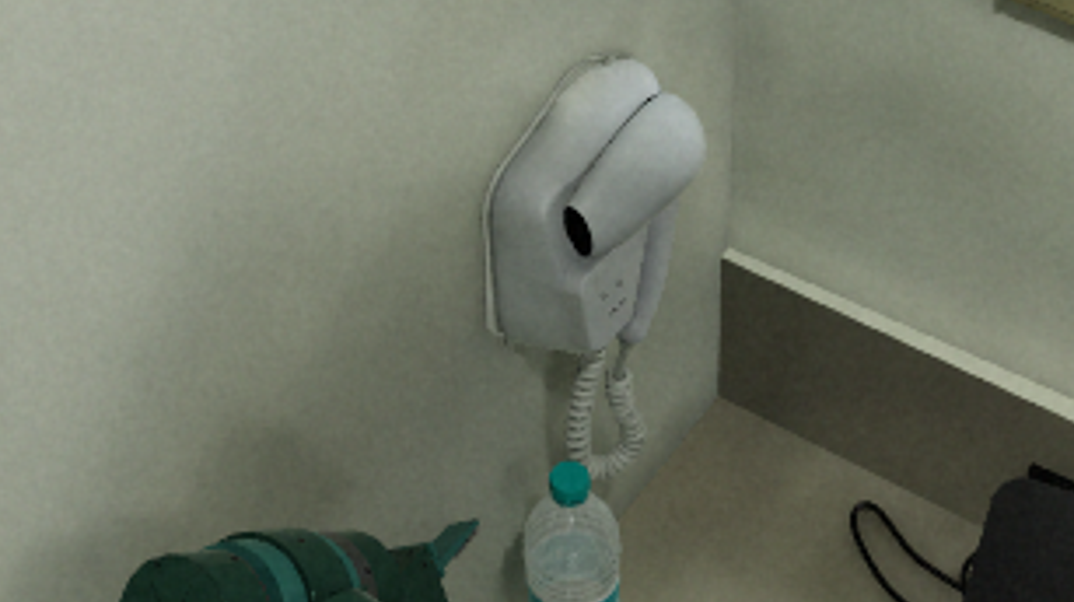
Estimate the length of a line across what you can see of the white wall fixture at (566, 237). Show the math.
Real size ≈ 20.8 cm
Edges: (556, 349), (582, 70)
Size in pixels = √((582 − 556)² + (349 − 70)²) = 280 px
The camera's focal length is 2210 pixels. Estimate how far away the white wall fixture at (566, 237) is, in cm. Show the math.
Distance from the camera = focal length × real size ÷ size in pixels = 2210 × 20.8 ÷ 280 = 164.2 cm
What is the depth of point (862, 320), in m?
1.918
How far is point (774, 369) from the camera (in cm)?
202.3
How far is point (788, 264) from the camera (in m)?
1.958
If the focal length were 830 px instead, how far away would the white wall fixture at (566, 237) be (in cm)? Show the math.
Distance from the camera = focal length × real size ÷ size in pixels = 830 × 20.8 ÷ 280 = 61.7 cm
